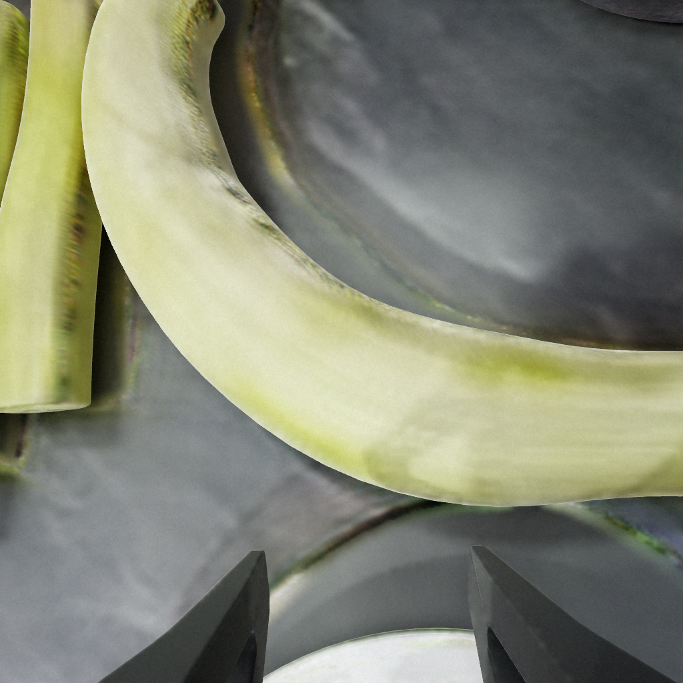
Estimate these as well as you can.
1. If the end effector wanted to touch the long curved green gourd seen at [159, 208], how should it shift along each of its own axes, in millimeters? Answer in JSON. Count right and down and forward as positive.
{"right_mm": -57, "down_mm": -68, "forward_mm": 63}
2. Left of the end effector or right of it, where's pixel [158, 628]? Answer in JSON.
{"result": "left"}
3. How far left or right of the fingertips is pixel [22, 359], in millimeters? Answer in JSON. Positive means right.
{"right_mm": -106}
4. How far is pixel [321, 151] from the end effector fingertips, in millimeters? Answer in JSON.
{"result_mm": 157}
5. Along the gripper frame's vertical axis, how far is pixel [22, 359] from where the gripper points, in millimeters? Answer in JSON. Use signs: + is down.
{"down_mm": -22}
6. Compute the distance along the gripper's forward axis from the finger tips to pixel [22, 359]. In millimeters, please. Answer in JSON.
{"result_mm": 64}
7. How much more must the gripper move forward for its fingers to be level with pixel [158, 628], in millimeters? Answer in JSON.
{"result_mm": 46}
